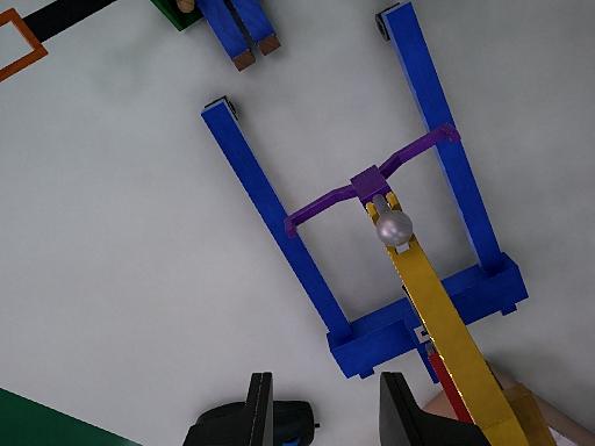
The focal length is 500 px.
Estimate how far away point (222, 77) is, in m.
0.331
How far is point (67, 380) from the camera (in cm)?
42.3
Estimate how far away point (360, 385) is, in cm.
45.6
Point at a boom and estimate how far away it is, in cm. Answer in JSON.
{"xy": [503, 424], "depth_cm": 15.3}
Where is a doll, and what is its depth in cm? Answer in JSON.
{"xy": [219, 9], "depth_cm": 29.8}
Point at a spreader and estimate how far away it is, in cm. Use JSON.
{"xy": [372, 187], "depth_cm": 21.9}
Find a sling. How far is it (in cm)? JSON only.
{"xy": [43, 23], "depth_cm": 23.2}
